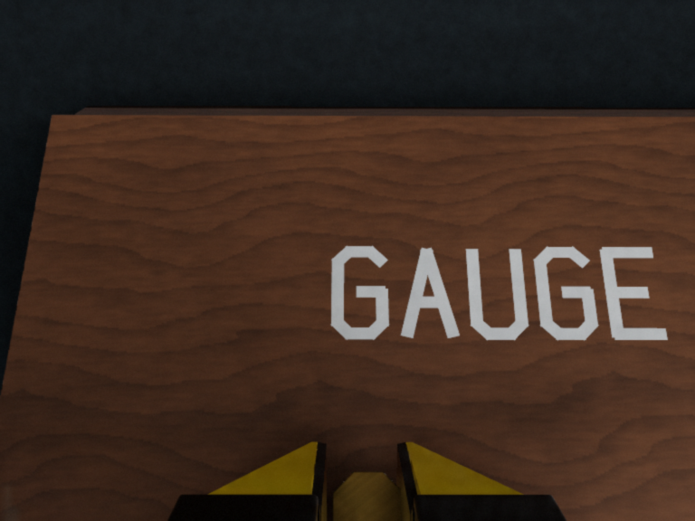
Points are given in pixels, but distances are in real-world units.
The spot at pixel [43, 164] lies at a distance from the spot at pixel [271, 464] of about 10 centimetres.
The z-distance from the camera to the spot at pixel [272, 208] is 19 centimetres.
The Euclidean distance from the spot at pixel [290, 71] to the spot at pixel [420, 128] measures 5 centimetres.
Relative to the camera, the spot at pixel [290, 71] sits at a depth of 23 centimetres.
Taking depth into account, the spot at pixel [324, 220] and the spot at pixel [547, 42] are 9 centimetres apart.
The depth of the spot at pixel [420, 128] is 20 centimetres.
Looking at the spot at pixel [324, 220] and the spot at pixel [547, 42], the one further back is the spot at pixel [547, 42].
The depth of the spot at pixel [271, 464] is 14 centimetres.
